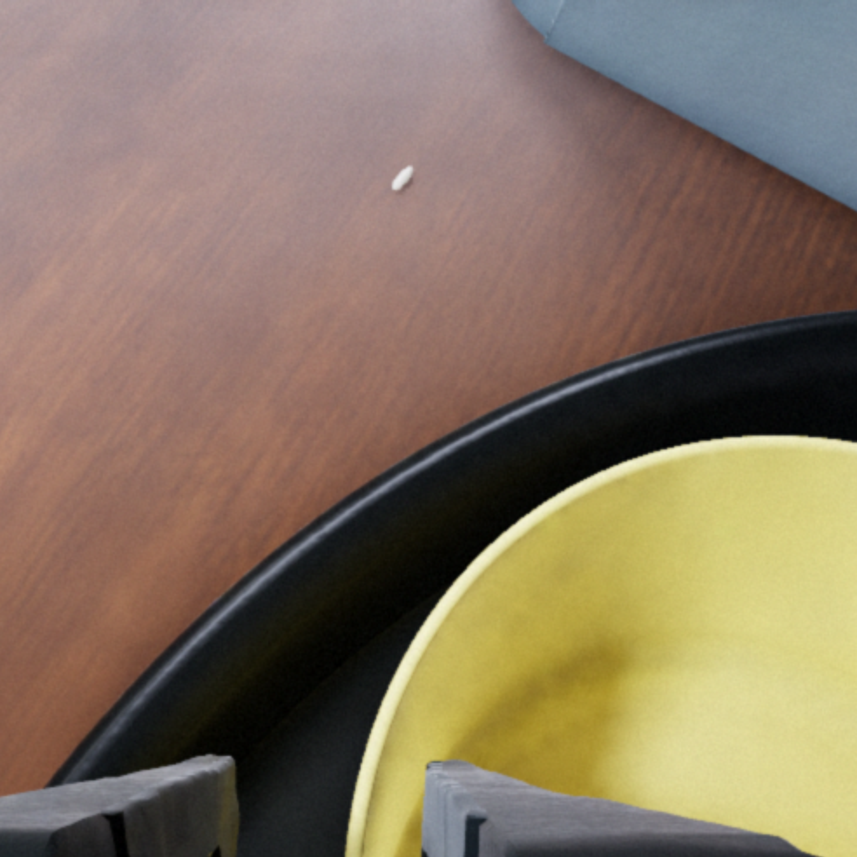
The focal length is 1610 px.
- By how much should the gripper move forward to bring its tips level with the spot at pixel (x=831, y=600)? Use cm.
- 4.6 centimetres.
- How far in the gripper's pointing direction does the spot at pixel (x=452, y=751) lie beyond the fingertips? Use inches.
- 1.3 inches.
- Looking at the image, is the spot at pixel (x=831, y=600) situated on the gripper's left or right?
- Right.
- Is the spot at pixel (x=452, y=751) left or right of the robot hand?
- Right.
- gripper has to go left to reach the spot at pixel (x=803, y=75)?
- No.
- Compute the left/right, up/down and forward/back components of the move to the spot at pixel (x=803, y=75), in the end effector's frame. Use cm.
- Right: 7.5 centimetres, up: 7.5 centimetres, forward: 11.6 centimetres.
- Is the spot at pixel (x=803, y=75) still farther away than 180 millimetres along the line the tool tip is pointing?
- No.
